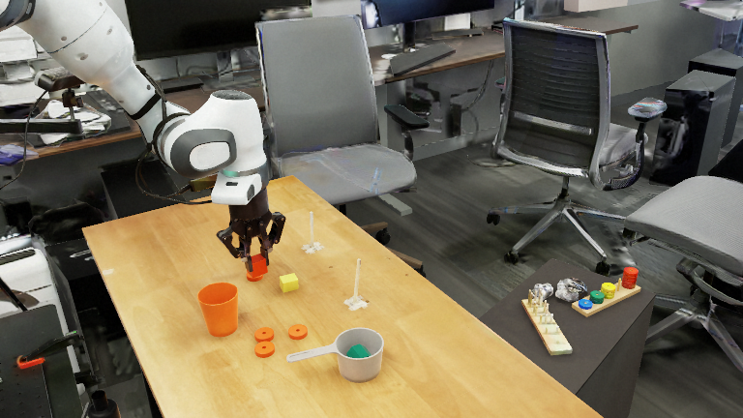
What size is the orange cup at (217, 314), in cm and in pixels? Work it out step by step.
Actual span: about 10.4 cm
Endpoints: (217, 282), (217, 336)
Span in the image = 336 - 282 = 54 px
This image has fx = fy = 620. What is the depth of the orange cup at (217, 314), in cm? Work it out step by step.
Distance = focal length * actual span / span in the image = 620 * 10.4 / 54 = 119.4 cm
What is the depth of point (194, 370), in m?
1.126
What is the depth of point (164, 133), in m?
1.045
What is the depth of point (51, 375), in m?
1.072
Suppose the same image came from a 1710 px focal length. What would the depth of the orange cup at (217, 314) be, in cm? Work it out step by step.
Distance = focal length * actual span / span in the image = 1710 * 10.4 / 54 = 329.3 cm
